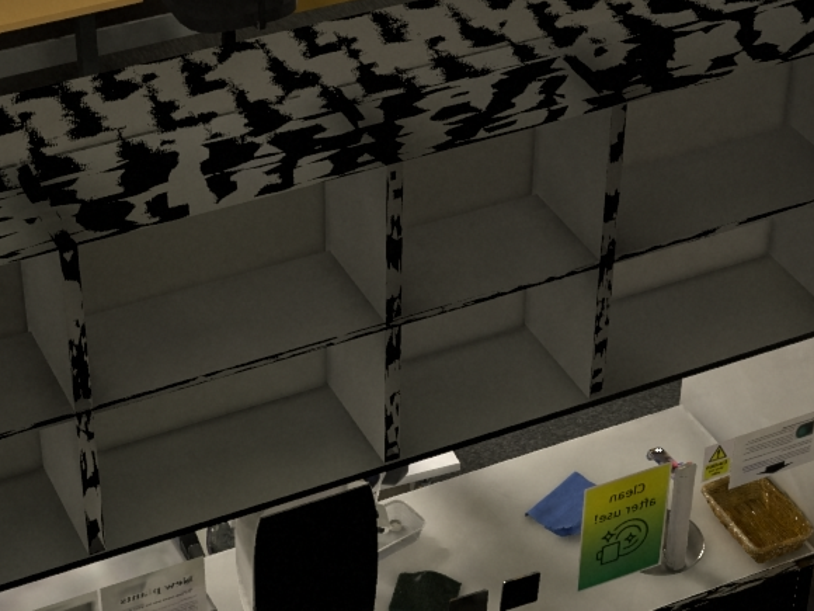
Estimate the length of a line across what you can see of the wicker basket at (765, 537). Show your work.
Physical size: about 23.9 cm
Edges: (724, 477), (791, 551)
Size in the image = sqrt((791 - 724)^2 + (551 - 477)^2) = 100 px
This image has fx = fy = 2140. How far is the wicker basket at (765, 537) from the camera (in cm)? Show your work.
Depth = focal length * physical size / size in the image = 2140 * 23.9 / 100 = 511.5 cm
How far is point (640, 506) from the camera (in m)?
4.490
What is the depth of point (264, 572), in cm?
409.4
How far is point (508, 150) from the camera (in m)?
4.166
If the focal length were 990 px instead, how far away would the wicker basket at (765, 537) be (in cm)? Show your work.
Depth = focal length * physical size / size in the image = 990 * 23.9 / 100 = 236.6 cm
